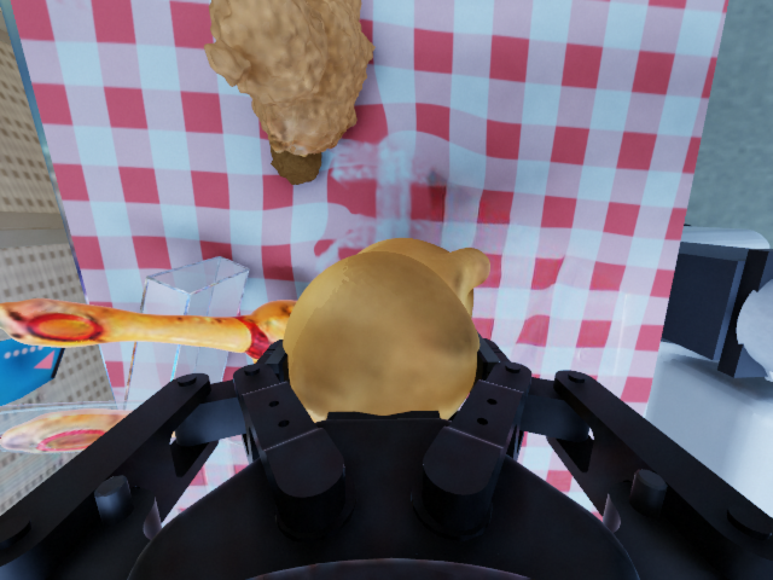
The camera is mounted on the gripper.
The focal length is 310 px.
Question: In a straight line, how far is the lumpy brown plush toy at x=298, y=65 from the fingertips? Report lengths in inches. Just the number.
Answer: 7.6

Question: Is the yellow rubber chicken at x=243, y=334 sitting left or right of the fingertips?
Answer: left

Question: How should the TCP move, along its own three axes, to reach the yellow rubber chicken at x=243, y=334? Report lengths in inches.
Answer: left 5.0, down 1.7 and forward 4.8

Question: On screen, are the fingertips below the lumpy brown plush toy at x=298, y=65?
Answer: yes

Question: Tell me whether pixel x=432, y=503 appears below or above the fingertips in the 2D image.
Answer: below

